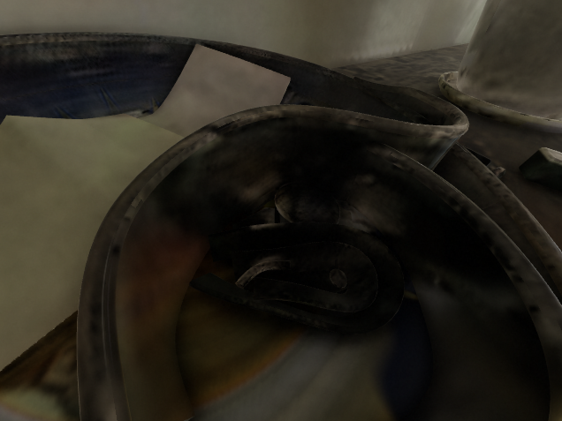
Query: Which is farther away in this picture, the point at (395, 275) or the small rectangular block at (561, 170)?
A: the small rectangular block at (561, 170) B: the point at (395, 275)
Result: A
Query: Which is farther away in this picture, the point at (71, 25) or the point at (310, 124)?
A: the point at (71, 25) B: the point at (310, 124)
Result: A
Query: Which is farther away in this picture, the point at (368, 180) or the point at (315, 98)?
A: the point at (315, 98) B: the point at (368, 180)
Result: A
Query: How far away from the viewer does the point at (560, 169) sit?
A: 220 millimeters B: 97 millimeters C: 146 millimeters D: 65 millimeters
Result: C
